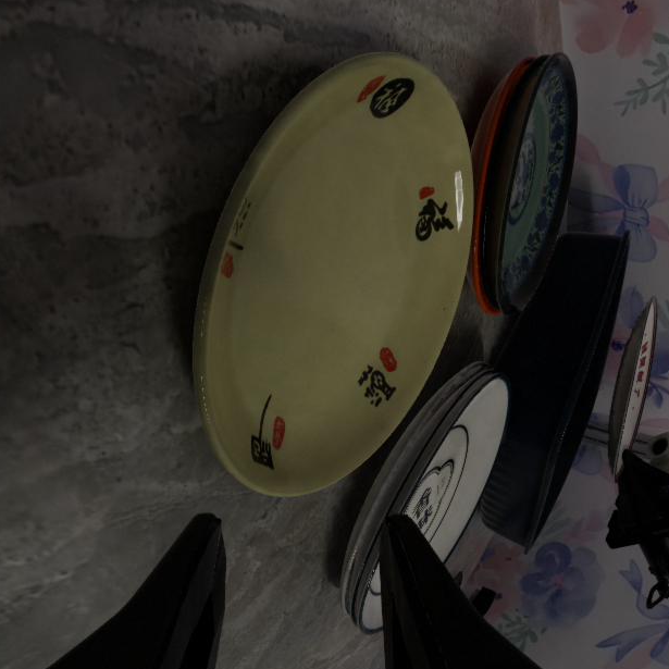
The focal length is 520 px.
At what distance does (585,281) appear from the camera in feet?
1.298

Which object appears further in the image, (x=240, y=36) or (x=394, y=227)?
(x=394, y=227)

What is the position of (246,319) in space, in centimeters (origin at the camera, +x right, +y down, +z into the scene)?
(-2.5, -0.4, 14.6)

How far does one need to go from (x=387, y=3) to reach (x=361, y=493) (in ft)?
0.760

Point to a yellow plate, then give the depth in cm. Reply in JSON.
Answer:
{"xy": [375, 255], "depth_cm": 19.2}

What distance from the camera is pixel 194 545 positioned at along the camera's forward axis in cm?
8.3

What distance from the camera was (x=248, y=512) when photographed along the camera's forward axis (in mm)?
190

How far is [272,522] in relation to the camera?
20.7cm

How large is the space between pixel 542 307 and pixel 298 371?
0.935ft

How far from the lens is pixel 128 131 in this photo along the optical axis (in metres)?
0.100

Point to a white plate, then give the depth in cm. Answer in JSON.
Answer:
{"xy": [643, 326], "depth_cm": 37.6}

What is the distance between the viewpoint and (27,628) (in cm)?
12.2

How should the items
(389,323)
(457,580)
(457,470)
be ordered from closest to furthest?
1. (389,323)
2. (457,470)
3. (457,580)

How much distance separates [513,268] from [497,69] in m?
0.121

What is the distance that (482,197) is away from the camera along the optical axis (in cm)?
22.7

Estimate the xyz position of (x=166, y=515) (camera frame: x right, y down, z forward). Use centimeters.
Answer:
(-5.1, 6.0, 15.4)

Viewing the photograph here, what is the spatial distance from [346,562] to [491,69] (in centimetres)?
26.4

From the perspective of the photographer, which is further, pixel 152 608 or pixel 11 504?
pixel 11 504

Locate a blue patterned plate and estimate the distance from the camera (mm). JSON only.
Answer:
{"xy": [542, 137], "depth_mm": 288}

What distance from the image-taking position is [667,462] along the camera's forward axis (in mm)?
513
